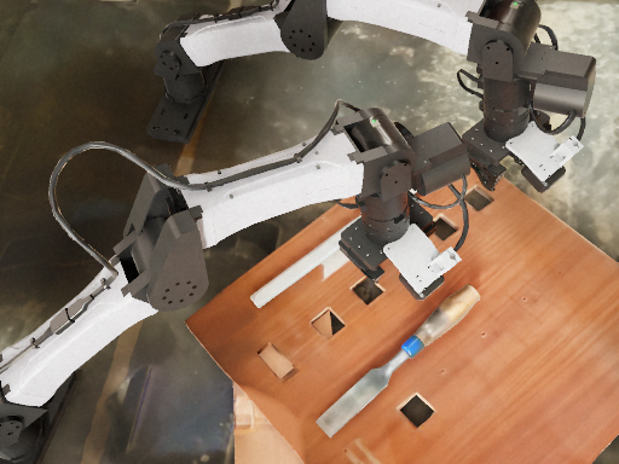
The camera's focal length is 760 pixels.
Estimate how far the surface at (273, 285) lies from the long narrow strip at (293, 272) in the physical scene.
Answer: 3.3 cm
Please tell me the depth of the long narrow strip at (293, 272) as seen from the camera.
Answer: 103.3 cm
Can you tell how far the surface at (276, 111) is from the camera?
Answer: 124.0 cm
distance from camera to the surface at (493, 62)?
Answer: 86.5 cm
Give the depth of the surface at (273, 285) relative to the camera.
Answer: 102.4 cm
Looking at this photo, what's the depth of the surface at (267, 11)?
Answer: 101.5 cm
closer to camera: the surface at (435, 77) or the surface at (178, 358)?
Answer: the surface at (178, 358)
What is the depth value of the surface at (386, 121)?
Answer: 79.7 cm
